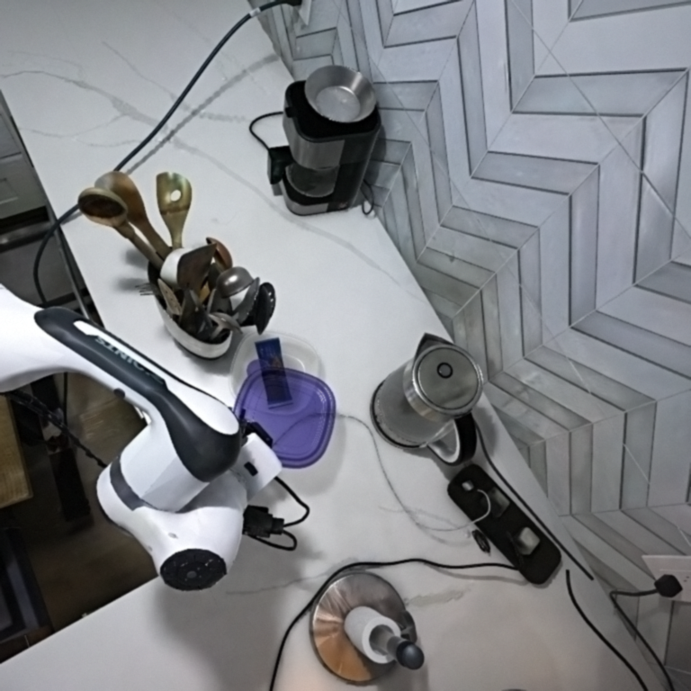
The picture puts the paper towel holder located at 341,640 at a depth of 934 millimetres.
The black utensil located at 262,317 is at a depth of 846 millimetres.
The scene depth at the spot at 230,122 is 1287 millimetres.
